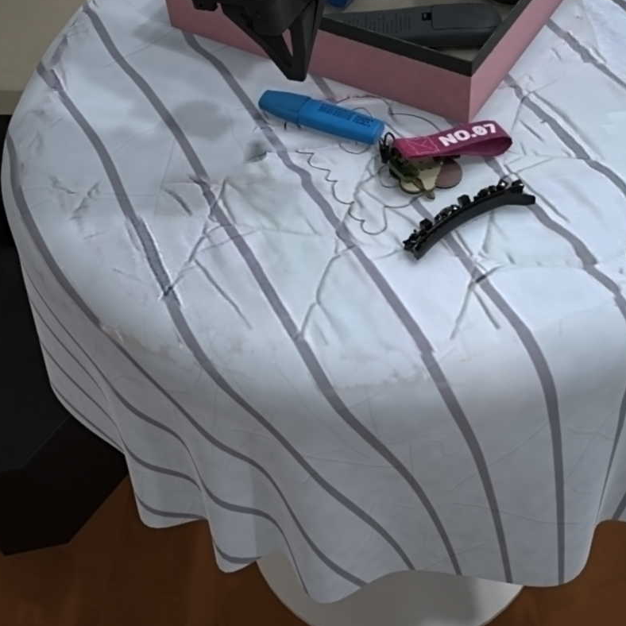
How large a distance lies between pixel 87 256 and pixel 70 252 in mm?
16

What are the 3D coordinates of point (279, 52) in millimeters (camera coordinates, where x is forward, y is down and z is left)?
(746, -190, 25)

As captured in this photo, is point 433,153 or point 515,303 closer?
point 515,303

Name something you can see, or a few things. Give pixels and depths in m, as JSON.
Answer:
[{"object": "black hair clip", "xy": [500, 199], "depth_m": 0.720}, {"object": "pink lanyard", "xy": [486, 136], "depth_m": 0.748}, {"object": "blue marker pen", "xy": [334, 123], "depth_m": 0.778}]

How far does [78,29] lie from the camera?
891mm

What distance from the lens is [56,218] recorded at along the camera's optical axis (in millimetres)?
754

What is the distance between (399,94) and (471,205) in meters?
0.135

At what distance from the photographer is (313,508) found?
754 millimetres

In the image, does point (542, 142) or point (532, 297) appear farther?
point (542, 142)

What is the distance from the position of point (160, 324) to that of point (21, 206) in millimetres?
167

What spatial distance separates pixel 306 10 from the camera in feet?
2.259

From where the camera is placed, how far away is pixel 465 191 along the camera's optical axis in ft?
2.439

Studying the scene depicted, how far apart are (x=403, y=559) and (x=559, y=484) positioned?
0.558ft

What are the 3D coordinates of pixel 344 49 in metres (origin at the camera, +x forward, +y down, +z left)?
(0.799, -0.206, -0.025)

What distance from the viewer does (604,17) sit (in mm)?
851

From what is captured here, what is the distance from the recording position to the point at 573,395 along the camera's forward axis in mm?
670

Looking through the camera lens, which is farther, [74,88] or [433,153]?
[74,88]

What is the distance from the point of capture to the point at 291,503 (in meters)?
0.764
